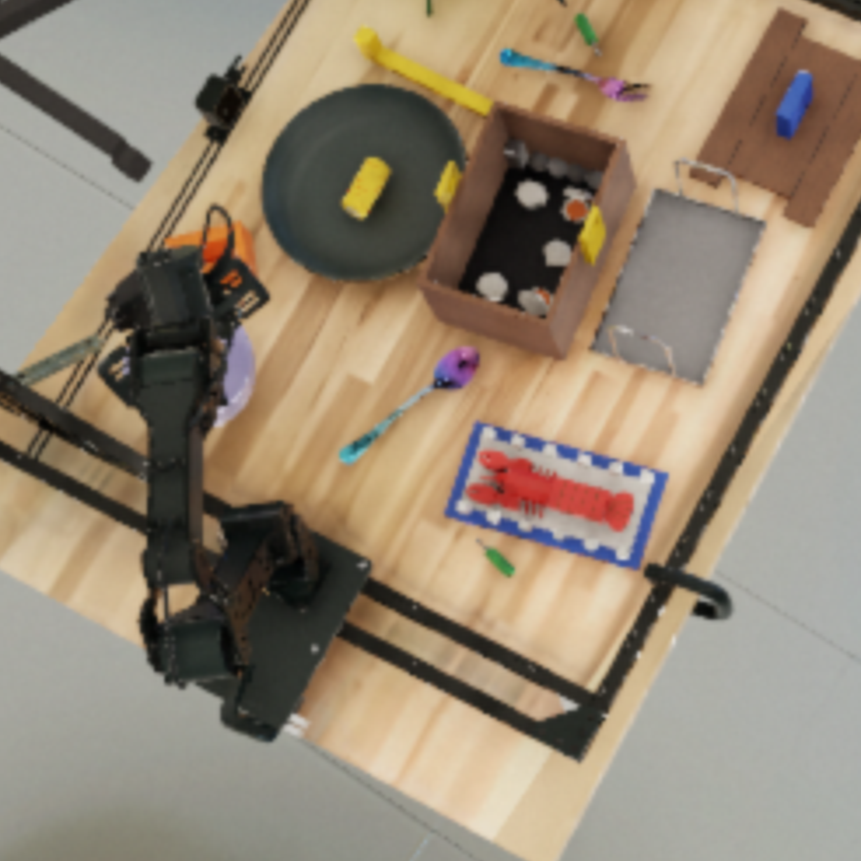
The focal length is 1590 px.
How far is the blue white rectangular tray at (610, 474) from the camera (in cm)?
181.6
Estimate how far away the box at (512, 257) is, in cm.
174.8
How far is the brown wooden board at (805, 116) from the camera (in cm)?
189.9
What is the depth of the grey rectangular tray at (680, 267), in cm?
187.8
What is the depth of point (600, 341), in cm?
181.9
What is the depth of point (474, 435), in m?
1.808
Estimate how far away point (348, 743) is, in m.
1.764
